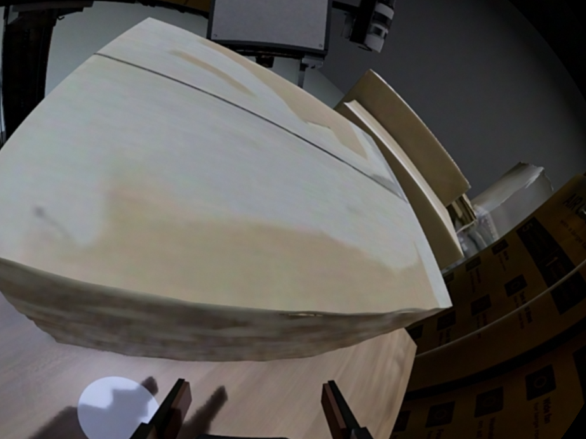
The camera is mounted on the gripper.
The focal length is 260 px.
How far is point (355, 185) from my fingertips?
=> From the end effector fingertips to point (355, 185) it is 14.8 cm.
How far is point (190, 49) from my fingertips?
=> From the end effector fingertips to point (190, 49) it is 23.2 cm.
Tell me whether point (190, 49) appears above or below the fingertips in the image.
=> Point (190, 49) appears above the fingertips in the image.
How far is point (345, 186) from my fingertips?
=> From the end effector fingertips to point (345, 186) it is 13.8 cm.
